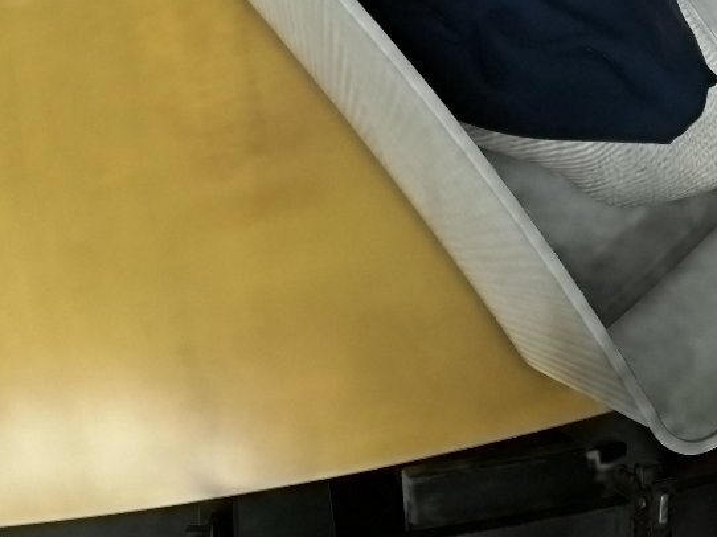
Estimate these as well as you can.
Prompt: How far from the camera would you say the point at (x=457, y=35) is (centimetres)?
Response: 27.1 cm

Prompt: Find the distance between the point at (x=671, y=45) and the camera. Answer in centimetres.
Response: 25.6 cm

Prompt: i need the depth for the point at (x=323, y=335)
Answer in centimetres.
Response: 36.5 cm

Prompt: When you look at this photo, can you tell me which of the two, the point at (x=274, y=353) or the point at (x=441, y=121), is positioned farther away from the camera that took it?
Response: The point at (x=274, y=353)

Prompt: How far off is the point at (x=236, y=303) from whoever took this picture (centimetres)?
Response: 36.1 cm

Prompt: Is the point at (x=593, y=495) more distant from the camera than 70 cm?
Response: No

